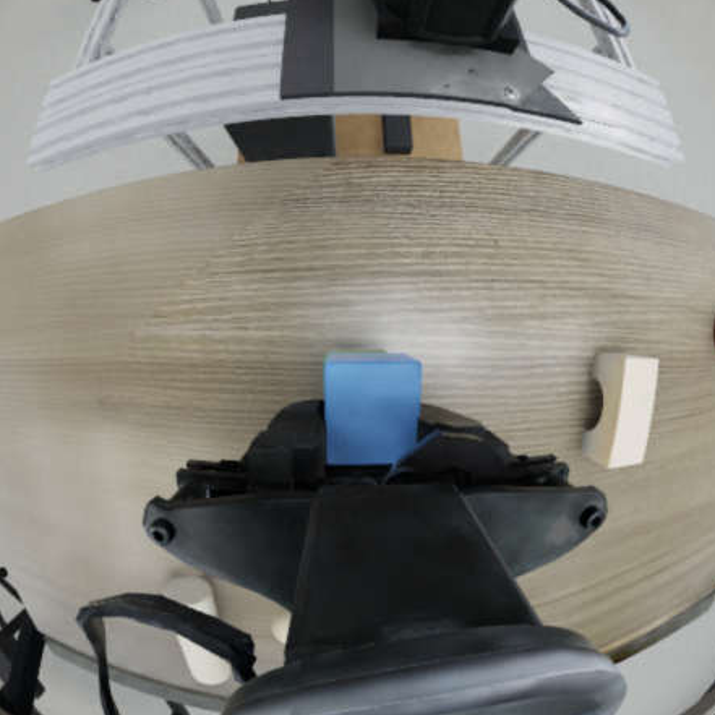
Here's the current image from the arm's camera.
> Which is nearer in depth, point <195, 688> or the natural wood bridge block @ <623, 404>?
I'd say the natural wood bridge block @ <623, 404>.
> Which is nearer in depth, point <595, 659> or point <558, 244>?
I'd say point <595, 659>.
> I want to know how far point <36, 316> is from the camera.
Approximately 16.8 centimeters.
